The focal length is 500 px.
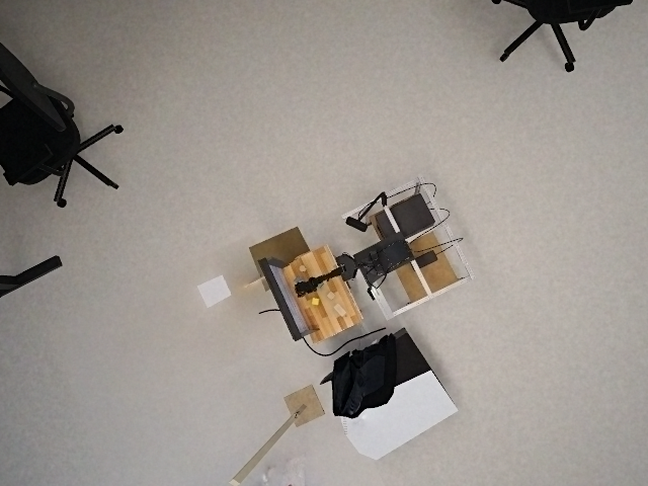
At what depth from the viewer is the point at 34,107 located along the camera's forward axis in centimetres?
230.7

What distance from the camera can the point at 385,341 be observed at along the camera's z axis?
2.33 meters

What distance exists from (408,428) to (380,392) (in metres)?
0.21

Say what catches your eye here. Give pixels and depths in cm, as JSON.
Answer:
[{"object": "white flat panel", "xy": [375, 436], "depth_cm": 229.8}, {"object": "black jacket", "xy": [367, 390], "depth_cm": 228.5}]

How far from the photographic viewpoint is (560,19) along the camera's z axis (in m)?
2.47

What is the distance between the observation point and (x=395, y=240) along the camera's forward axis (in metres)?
2.33

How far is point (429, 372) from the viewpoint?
2.30 meters

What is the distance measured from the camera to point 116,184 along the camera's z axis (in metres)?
3.16

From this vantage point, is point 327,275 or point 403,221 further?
point 403,221

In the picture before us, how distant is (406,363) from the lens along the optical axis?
2.32m

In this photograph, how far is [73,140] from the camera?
2.72 metres

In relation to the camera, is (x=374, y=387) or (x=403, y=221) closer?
(x=374, y=387)

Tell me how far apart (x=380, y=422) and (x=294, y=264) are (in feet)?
2.73

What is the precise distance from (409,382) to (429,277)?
61.7 cm

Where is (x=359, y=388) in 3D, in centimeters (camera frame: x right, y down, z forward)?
(16.4, 66.4, 228.9)

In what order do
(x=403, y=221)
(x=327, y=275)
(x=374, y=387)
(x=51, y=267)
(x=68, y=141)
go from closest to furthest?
(x=327, y=275), (x=374, y=387), (x=403, y=221), (x=68, y=141), (x=51, y=267)

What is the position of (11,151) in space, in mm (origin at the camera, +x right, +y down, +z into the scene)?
(-1723, -505, 2763)

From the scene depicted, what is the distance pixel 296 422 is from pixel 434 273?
1.15 m
